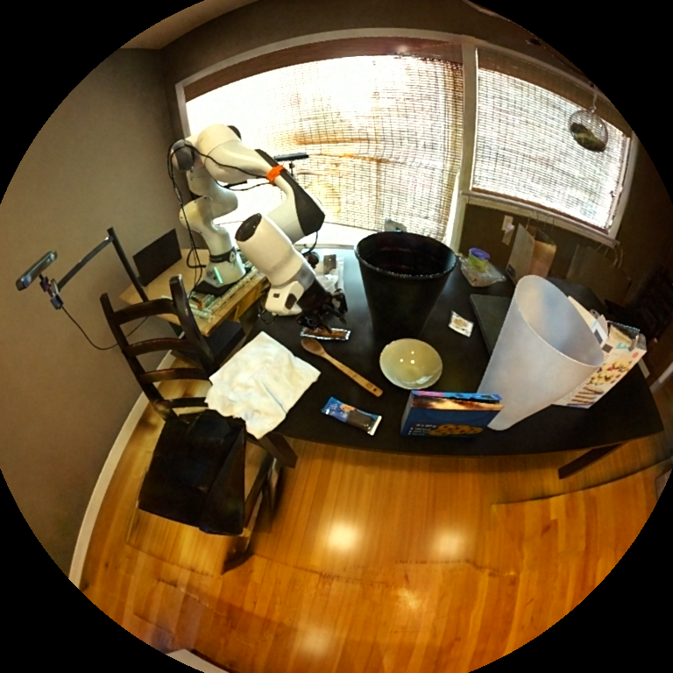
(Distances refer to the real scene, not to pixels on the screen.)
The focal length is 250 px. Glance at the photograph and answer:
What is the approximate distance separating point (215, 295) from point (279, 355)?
0.493m

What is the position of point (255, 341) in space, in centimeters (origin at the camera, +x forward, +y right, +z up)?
(77.2, -26.1, -1.5)

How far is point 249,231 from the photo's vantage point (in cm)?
39.6

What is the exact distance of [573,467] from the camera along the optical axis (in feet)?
2.608

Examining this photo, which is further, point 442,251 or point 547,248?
point 547,248

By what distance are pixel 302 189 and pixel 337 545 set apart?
1363 mm

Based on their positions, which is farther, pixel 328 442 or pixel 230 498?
pixel 230 498

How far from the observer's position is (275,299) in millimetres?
495

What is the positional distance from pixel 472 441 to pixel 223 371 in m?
0.707

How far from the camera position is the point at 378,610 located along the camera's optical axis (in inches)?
24.37

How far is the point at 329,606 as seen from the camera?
0.649m

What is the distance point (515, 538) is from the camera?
2.421 feet

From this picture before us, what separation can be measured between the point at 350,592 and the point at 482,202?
7.560 feet

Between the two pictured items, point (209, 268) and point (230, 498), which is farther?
point (209, 268)

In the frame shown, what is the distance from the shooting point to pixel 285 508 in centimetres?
102.6

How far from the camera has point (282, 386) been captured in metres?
0.636

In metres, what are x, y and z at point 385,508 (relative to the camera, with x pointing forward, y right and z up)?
(1.000, 0.238, -0.842)

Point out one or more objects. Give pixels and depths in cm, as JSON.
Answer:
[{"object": "black chair", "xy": [202, 464], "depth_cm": 77.8}, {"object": "blue cookie box", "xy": [451, 410], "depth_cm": 43.1}, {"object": "brown spoon", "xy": [312, 343], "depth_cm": 76.2}, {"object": "bowl", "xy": [416, 364], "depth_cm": 67.2}, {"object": "white bin", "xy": [552, 356], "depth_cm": 29.2}, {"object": "black bin", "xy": [393, 266], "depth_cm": 76.9}]
